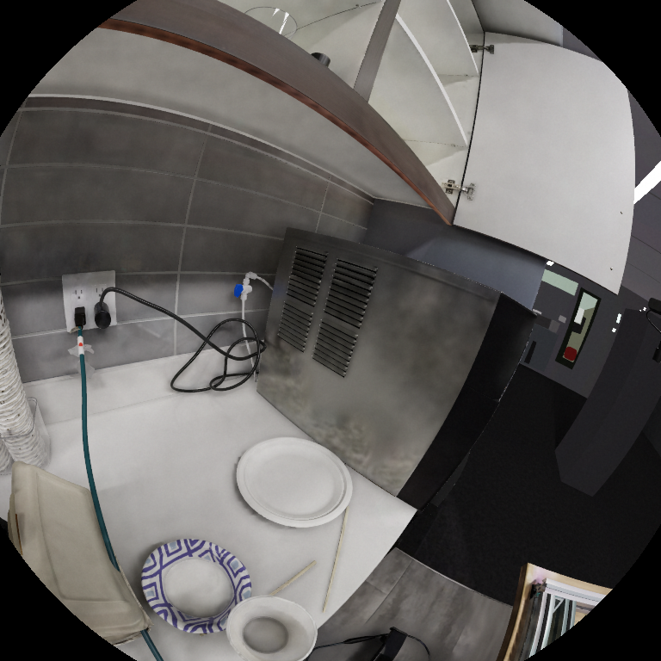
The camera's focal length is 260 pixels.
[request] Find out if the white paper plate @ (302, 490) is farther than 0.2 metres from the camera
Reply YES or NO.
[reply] YES
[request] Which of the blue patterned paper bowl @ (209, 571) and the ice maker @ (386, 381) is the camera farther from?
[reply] the ice maker
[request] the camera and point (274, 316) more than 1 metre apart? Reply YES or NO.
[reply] NO
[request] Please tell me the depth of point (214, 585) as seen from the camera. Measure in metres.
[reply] approximately 0.220 metres
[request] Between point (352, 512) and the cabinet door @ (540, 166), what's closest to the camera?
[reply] point (352, 512)
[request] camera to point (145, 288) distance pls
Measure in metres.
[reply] approximately 0.449 metres
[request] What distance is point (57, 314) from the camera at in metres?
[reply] approximately 0.306 metres
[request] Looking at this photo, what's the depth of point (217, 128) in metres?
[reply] approximately 0.406 metres
